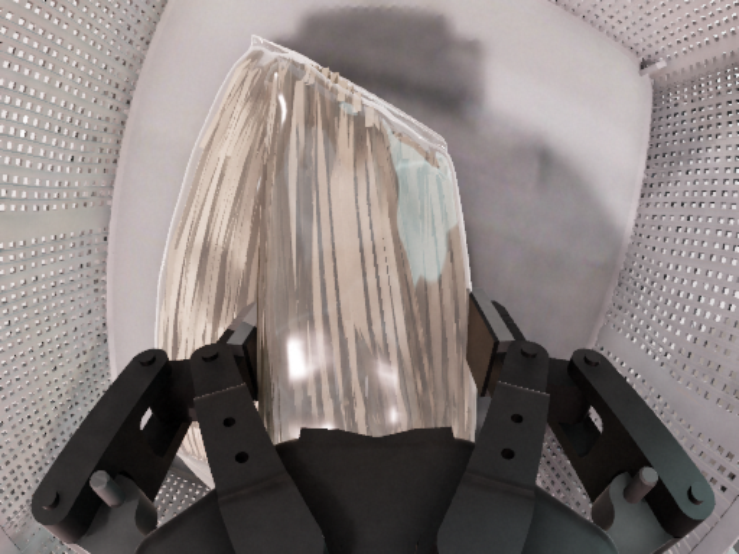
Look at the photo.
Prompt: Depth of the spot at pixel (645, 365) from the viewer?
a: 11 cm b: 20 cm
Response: a

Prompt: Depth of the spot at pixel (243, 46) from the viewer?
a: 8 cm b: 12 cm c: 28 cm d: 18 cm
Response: b

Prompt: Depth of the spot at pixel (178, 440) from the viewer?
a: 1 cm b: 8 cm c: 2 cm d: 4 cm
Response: b

